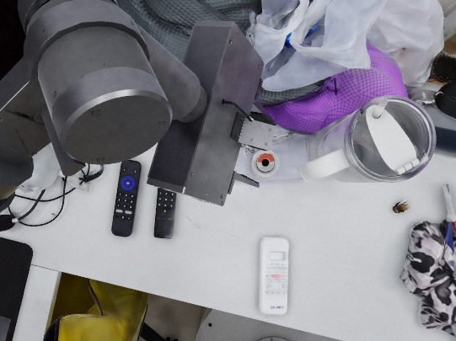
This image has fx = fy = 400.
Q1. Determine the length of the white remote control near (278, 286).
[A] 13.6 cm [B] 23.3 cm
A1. A

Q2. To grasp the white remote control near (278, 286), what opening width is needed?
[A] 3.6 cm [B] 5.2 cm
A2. B

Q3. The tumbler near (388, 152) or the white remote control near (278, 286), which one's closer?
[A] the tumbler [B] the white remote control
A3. A

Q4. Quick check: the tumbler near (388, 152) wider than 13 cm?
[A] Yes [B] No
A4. B

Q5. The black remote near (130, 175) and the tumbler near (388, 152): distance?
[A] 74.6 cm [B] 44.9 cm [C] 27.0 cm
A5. B

